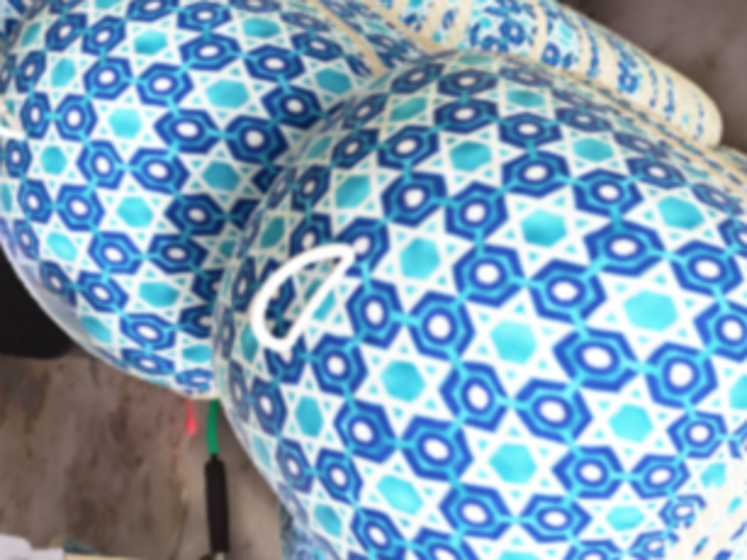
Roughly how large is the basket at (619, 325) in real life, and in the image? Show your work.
True span ≈ 20.3 cm
Opposite edges: (280, 175), (714, 523)
Apparent span = sqrt((714 - 280)^2 + (523 - 175)^2) = 556 px
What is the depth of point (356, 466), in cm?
39.1
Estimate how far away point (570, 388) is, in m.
0.368
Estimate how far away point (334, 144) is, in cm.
43.7
